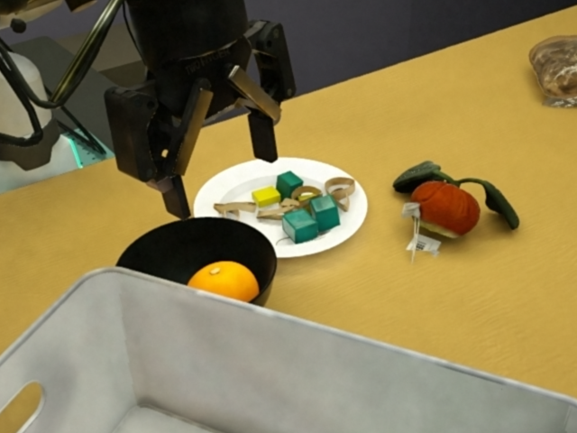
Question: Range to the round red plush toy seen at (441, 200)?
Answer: Roughly 72.0 centimetres

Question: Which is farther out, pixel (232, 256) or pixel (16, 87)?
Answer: Pixel (232, 256)

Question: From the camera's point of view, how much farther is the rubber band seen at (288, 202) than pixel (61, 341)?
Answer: Roughly 34.3 centimetres

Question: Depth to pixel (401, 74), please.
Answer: Roughly 116.6 centimetres

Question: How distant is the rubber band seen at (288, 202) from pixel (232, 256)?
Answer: Roughly 13.3 centimetres

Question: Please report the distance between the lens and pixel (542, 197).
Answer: Roughly 82.6 centimetres

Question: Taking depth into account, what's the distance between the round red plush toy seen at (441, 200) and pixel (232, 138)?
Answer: Roughly 39.9 centimetres

